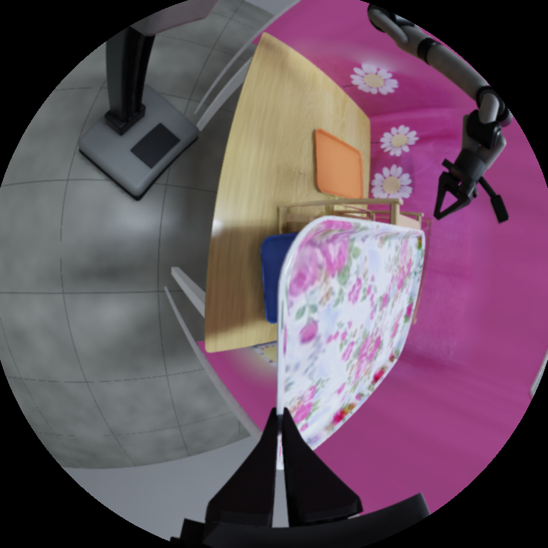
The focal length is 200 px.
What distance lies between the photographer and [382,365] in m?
0.257

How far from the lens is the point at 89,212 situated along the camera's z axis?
26.18 inches

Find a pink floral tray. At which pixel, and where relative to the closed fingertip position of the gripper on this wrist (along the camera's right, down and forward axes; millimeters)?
(358,293), offset (59, -71, 35)

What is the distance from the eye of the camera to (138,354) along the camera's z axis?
954 millimetres

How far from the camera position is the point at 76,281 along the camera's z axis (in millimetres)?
675

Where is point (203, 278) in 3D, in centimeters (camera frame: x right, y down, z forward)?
(-43.1, 2.8, 115.0)

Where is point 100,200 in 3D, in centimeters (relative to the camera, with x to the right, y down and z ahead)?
(-88.9, -37.6, 69.2)

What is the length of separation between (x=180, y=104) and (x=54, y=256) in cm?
111.5

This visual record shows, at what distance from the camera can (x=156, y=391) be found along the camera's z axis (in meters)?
1.045

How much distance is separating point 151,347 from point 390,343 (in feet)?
4.094

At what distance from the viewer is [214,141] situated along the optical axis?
3.245ft

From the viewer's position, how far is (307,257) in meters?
0.094

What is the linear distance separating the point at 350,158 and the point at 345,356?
0.752m

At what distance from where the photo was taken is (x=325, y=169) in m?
0.562

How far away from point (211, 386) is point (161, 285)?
888 mm

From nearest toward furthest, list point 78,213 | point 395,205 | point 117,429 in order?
point 395,205 < point 78,213 < point 117,429

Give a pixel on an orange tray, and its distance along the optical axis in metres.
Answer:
(342, 175), 0.622 metres

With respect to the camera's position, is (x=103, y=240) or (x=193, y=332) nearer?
(x=103, y=240)

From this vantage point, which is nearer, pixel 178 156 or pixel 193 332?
pixel 178 156
